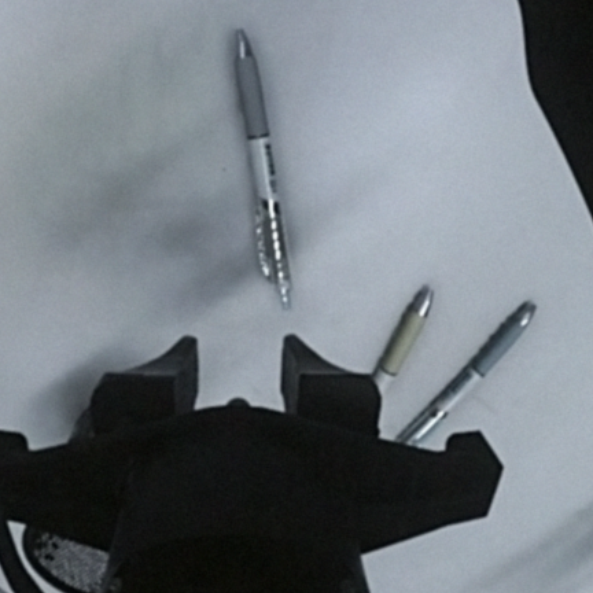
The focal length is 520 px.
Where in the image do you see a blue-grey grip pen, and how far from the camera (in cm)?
[512,328], 30.3 cm

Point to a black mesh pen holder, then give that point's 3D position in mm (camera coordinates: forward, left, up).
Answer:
(28, 545), at (216, 131, -131)

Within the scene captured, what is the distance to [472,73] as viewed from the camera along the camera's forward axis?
252mm

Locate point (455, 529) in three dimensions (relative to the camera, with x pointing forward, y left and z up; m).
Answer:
(0.383, -0.132, -0.191)

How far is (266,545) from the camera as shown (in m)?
0.083

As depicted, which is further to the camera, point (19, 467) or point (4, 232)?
point (4, 232)

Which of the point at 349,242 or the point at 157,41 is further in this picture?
the point at 349,242

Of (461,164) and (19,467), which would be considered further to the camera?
(461,164)

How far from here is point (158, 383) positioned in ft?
0.438

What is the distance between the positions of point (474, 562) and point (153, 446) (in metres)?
0.405

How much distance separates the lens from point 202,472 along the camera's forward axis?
10.1 centimetres

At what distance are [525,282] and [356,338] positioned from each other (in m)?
0.112

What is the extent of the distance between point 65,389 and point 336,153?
0.217 m

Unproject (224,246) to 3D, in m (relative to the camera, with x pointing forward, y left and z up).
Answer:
(0.274, 0.039, 0.027)

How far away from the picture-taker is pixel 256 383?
30.8 cm

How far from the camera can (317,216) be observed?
27.3cm

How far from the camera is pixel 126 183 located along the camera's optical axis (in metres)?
0.255

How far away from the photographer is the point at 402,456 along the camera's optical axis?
0.124 metres

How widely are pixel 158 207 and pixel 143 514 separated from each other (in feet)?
0.641

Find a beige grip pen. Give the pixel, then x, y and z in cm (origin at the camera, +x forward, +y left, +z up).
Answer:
(393, 360), at (29.9, -5.7, -3.8)

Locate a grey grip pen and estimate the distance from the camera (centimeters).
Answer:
(266, 164), 24.8 centimeters
